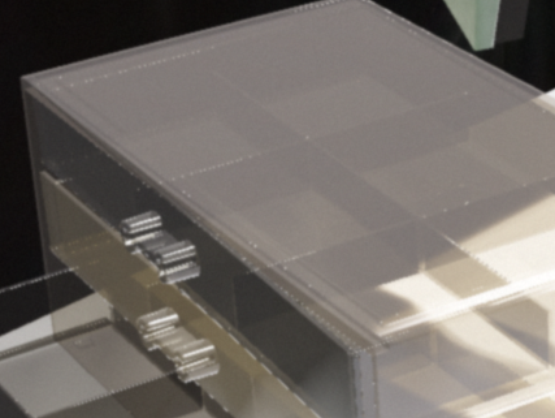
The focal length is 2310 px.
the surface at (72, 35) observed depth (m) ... 1.9
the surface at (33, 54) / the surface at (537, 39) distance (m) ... 0.5
